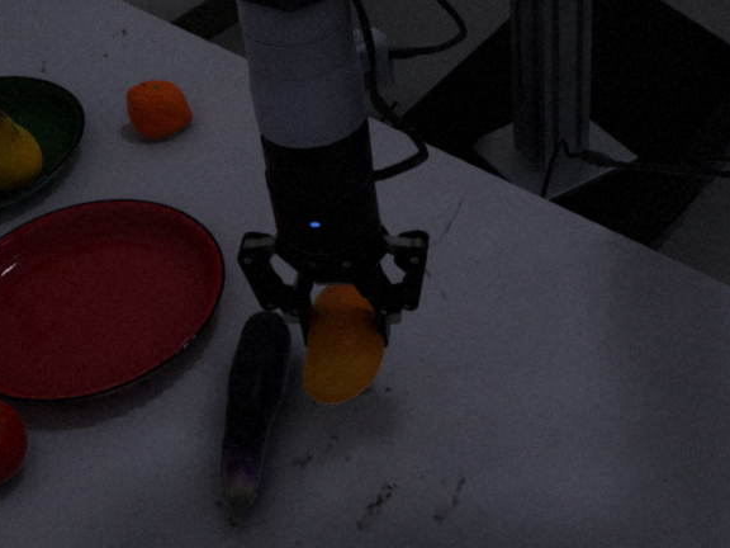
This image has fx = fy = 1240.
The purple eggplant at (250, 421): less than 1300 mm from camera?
yes

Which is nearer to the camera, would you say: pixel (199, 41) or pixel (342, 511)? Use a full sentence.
Comparing pixel (199, 41) and pixel (342, 511), the smaller distance from the camera belongs to pixel (342, 511).

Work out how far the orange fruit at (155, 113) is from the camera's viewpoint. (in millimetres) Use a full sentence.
The depth of the orange fruit at (155, 113) is 1261 mm.

